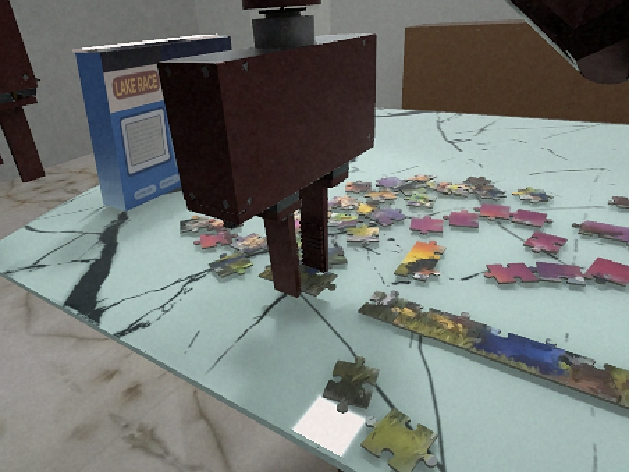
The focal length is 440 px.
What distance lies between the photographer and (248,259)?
1.342 feet

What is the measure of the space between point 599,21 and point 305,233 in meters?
0.255

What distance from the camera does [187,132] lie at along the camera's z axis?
0.754 ft

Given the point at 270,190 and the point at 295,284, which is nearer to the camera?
the point at 270,190

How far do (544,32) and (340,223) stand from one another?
14.13 inches

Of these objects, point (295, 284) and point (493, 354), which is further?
point (295, 284)

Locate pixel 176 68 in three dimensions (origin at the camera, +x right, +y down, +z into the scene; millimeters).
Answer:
(-69, -83, 215)

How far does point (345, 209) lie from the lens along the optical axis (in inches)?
19.73

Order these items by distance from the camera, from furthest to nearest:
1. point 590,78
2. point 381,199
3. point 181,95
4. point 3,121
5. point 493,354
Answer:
1. point 381,199
2. point 3,121
3. point 493,354
4. point 181,95
5. point 590,78

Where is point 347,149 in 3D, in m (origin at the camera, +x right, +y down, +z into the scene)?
(0.023, -0.062, 0.317)

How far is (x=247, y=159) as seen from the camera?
23.0 centimetres

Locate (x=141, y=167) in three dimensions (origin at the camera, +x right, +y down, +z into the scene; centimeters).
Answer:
(-21.4, -8.4, 53.4)

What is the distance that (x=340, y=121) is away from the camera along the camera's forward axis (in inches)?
11.83

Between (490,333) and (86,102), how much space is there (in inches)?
18.84

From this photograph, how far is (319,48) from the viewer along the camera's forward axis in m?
0.262

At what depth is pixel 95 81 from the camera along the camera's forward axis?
47.4 cm

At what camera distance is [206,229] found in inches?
18.60

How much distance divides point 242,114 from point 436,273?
0.227 metres

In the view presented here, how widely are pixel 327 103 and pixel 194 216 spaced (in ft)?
0.887

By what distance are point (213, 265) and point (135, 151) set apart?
0.701 feet

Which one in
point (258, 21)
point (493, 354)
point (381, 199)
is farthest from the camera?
point (381, 199)

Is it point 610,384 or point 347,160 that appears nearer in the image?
point 610,384

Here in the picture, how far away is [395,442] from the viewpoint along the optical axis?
0.762 ft
